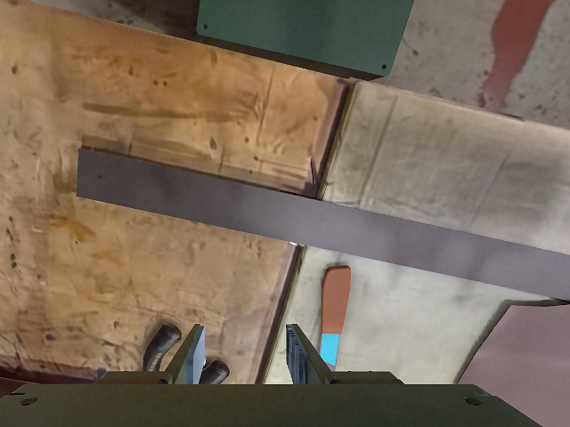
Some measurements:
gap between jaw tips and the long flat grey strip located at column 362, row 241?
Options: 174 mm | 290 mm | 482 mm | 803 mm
174 mm
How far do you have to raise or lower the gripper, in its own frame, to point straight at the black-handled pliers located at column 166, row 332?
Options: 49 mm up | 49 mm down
49 mm down
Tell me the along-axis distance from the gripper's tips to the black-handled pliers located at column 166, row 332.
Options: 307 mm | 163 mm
163 mm
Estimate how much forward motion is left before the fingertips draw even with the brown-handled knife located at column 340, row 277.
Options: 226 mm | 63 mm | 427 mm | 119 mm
119 mm
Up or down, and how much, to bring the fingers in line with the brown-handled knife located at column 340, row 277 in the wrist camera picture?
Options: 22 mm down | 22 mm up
22 mm up
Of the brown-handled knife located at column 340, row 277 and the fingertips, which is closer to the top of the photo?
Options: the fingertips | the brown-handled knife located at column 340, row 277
the brown-handled knife located at column 340, row 277
